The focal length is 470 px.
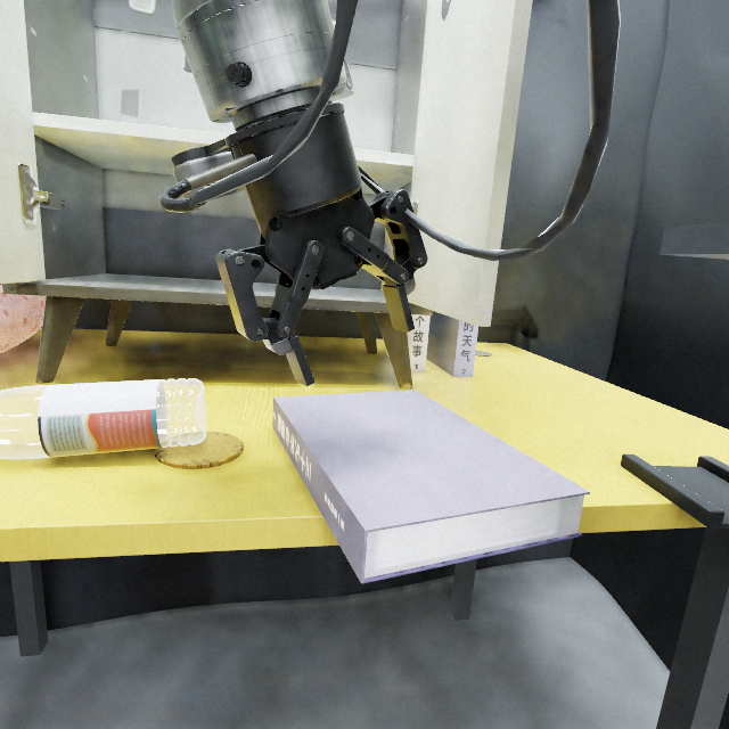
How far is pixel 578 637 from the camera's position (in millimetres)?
1222

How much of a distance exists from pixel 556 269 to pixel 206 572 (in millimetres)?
1136

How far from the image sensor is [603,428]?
57.6cm

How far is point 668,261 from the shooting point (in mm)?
1002

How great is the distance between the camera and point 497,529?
0.30 metres

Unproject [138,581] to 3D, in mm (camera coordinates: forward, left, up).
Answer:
(1177, 570, -547)

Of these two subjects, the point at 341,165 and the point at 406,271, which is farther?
the point at 406,271

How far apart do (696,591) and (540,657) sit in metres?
0.76

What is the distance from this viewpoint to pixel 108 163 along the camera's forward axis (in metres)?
0.76

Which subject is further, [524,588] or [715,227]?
[524,588]

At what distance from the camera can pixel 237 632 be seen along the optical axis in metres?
1.16

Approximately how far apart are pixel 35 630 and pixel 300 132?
1327 millimetres

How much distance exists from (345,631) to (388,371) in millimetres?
779

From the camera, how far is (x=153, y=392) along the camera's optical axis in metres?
0.40

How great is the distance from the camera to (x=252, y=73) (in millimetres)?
246

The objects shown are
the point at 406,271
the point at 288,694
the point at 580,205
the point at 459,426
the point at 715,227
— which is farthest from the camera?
the point at 288,694

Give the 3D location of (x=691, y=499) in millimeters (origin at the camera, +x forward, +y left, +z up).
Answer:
(376, -263, -109)
